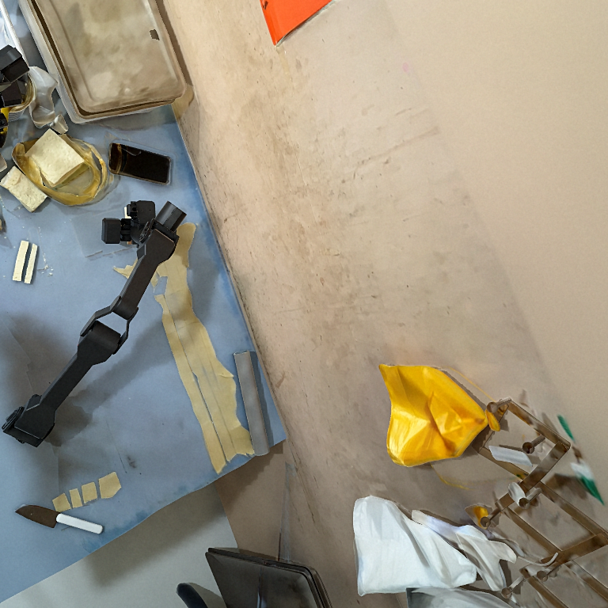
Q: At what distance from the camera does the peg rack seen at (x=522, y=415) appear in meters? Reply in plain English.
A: Approximately 1.05 m.
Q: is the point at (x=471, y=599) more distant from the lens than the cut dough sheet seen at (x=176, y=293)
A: No.
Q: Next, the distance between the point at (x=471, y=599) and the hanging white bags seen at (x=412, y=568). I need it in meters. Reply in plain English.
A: About 0.16 m apart.
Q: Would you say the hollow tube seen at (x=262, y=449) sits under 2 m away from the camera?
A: Yes.
